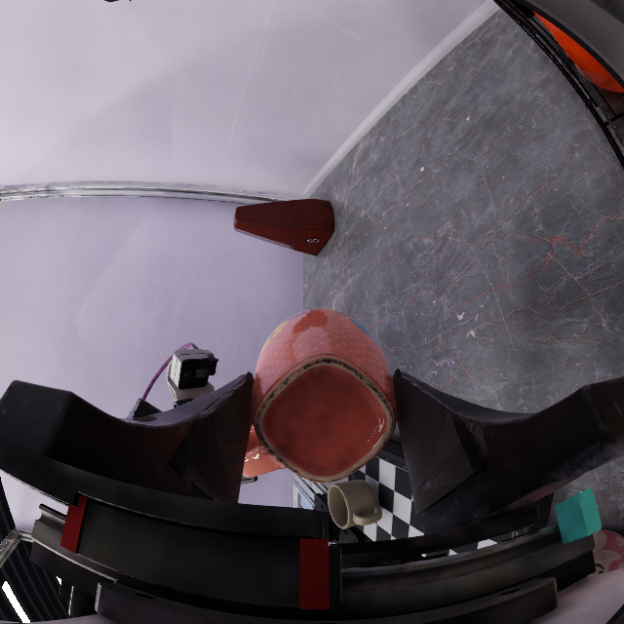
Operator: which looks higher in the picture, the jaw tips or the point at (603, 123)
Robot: the point at (603, 123)
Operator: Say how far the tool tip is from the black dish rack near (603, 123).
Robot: 0.265 m
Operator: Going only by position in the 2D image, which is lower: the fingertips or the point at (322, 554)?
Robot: the point at (322, 554)
